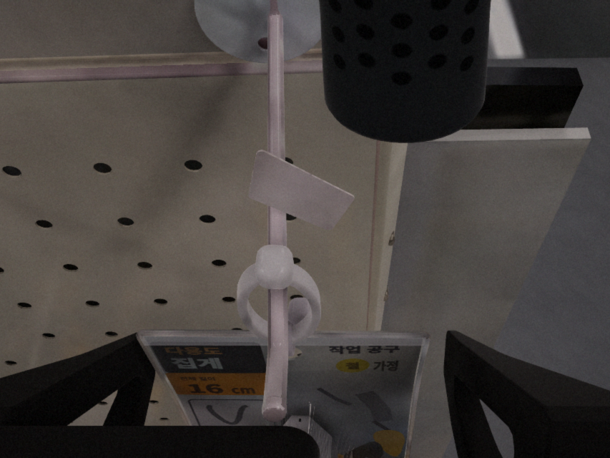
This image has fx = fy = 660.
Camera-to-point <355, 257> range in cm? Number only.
25.9
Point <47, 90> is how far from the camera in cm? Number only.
18.8
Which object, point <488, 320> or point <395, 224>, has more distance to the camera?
point <488, 320>
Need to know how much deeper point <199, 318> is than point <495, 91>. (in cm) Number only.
5.2
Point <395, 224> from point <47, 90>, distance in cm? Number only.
13.6
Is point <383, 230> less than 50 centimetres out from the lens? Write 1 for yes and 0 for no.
1
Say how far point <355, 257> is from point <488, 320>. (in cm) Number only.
14.5
